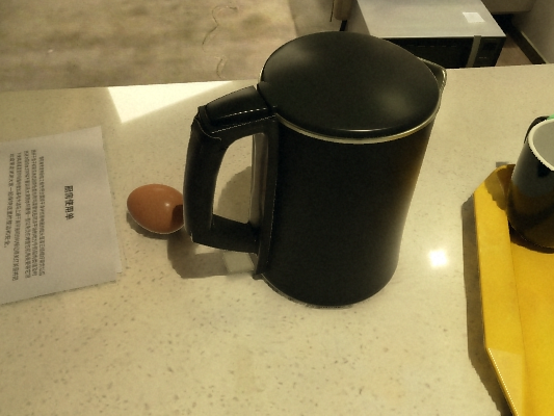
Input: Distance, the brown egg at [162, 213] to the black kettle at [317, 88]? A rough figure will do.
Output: about 20 cm
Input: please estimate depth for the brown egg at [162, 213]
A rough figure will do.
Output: about 47 cm
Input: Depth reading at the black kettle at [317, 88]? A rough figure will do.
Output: about 35 cm
